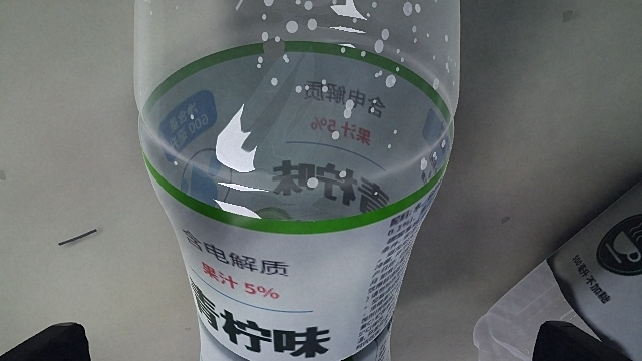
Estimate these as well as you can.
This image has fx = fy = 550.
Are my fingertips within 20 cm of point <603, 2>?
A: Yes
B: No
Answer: A
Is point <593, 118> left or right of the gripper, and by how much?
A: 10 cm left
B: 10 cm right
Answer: B
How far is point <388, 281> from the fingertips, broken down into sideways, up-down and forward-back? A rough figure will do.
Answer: 2 cm right; 1 cm up; 1 cm forward
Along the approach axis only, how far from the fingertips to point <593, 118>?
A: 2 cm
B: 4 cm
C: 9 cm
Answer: C
